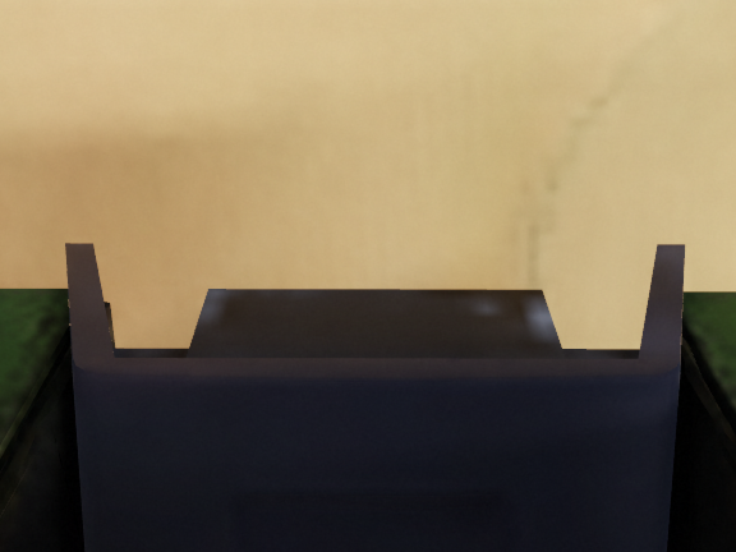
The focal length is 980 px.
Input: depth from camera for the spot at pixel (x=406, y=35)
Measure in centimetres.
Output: Close to 12.4 cm.
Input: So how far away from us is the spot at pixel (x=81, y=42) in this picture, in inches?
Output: Maybe 4.9 in.
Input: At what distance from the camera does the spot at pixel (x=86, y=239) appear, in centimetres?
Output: Looks like 13.9 cm.
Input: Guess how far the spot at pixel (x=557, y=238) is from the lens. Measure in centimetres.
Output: 13.7 cm from the camera.
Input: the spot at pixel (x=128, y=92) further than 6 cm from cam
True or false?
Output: True.
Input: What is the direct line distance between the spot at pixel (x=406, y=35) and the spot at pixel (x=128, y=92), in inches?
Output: Around 1.5 in, point to point.
